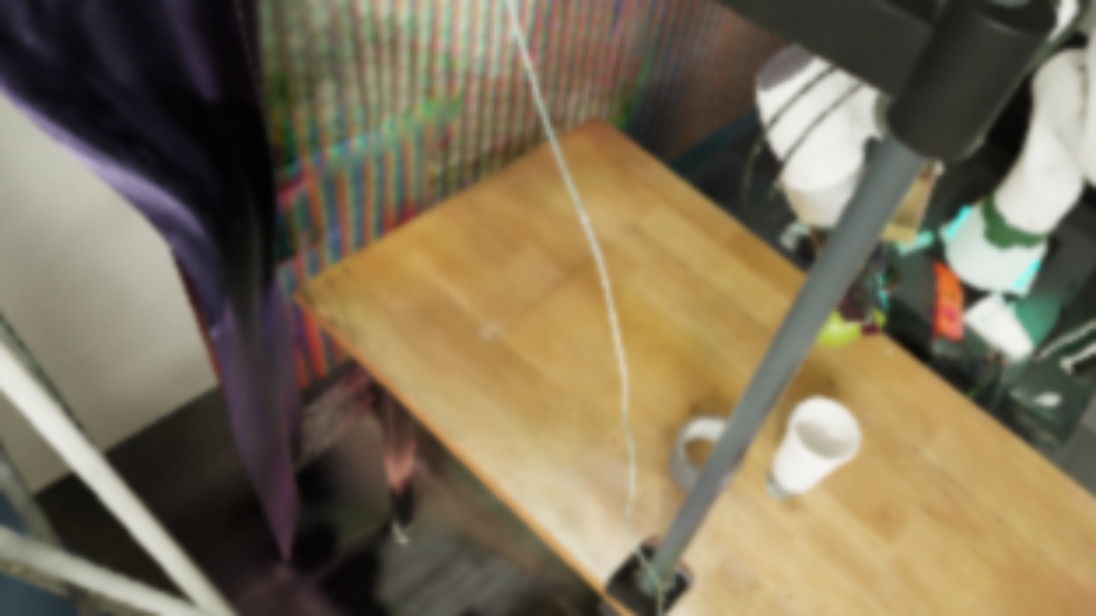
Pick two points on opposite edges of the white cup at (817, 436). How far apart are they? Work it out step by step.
Physical span ≈ 13.0 cm
Endpoints: (775, 479), (845, 409)
Span in the image = √((845 - 775)² + (479 - 409)²) = 99 px
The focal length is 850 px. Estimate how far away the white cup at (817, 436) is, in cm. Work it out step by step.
Distance from the camera = focal length · physical span / span in the image = 850 · 13.0 / 99 = 111.6 cm
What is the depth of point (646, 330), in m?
1.226
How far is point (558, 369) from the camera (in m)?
1.156
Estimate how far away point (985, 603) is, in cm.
109.4
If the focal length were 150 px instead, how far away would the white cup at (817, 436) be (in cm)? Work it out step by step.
Distance from the camera = focal length · physical span / span in the image = 150 · 13.0 / 99 = 19.7 cm
